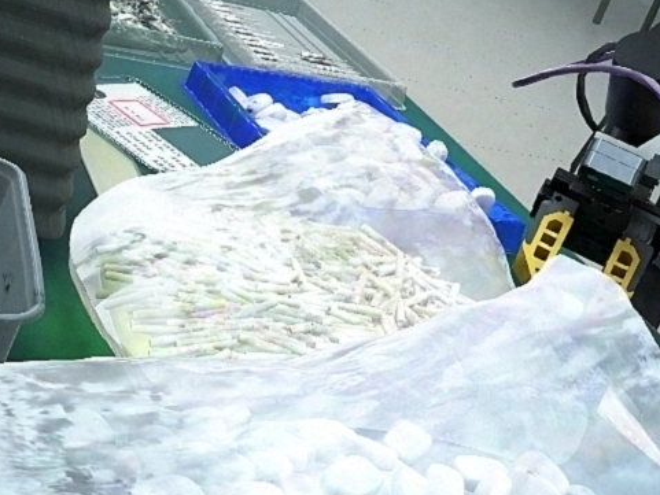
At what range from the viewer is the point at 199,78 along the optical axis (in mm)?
1011

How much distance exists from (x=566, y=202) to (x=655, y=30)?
154 mm

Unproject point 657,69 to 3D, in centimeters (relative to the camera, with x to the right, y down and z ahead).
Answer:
(24.4, -13.3, 78.4)

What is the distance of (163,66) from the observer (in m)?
1.06

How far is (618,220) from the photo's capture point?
794 mm

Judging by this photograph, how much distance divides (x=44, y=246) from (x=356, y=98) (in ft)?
1.69

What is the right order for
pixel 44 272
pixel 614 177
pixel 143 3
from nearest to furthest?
pixel 44 272 → pixel 614 177 → pixel 143 3

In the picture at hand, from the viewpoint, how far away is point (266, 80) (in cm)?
106.1

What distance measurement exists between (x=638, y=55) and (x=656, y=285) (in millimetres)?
362

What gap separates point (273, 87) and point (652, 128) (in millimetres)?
404

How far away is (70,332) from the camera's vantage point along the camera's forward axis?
60.6 cm

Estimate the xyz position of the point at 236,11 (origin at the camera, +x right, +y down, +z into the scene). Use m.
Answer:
(-0.115, -0.291, 1.312)

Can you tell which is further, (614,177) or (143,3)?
(143,3)

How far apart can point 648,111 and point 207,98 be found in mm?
403

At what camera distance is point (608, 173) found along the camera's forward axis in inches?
28.85

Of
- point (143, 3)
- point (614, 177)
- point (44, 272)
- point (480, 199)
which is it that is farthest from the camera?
point (143, 3)

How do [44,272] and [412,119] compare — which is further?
[412,119]

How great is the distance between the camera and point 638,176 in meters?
0.73

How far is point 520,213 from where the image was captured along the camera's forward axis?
102.9 cm

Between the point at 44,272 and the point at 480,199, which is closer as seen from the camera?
the point at 44,272

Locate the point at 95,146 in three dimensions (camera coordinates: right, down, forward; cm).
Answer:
(-18.3, -7.9, 83.7)

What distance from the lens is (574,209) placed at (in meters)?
0.79

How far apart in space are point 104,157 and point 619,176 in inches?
15.18
